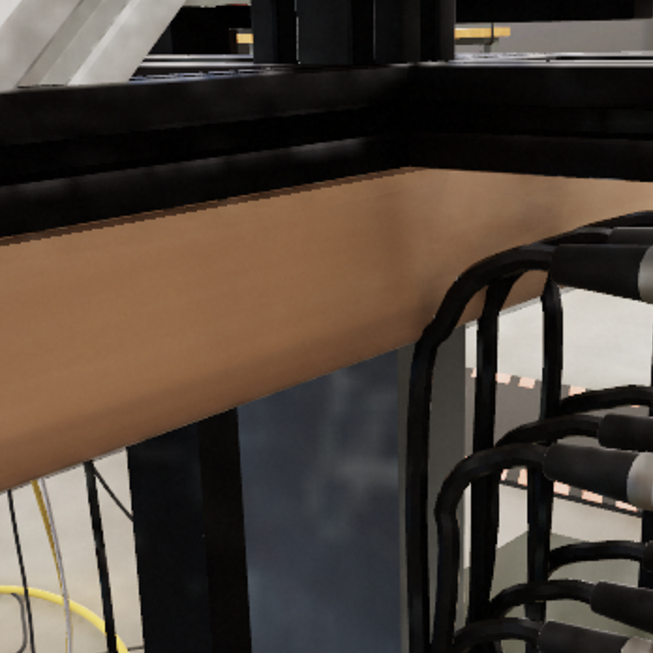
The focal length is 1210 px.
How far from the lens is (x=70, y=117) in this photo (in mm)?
182

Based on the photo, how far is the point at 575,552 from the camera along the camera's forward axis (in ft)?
1.040

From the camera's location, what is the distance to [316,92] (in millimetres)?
225

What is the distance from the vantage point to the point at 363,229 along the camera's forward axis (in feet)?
0.800

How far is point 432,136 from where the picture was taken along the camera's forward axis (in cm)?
24.5

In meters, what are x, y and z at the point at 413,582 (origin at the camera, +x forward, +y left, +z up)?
(0.275, -0.020, -0.059)

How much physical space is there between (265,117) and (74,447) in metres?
0.067

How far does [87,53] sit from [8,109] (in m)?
0.023

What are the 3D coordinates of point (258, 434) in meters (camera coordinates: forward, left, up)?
(0.423, 0.024, -0.038)

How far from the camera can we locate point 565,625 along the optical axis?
0.262 metres

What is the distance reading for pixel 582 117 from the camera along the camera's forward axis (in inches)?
9.07

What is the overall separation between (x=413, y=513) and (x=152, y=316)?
0.315 ft

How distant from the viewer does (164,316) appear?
20.4 cm

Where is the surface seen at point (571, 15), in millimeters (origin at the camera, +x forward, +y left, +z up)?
(658, -129, 162)

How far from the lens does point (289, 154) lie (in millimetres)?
221
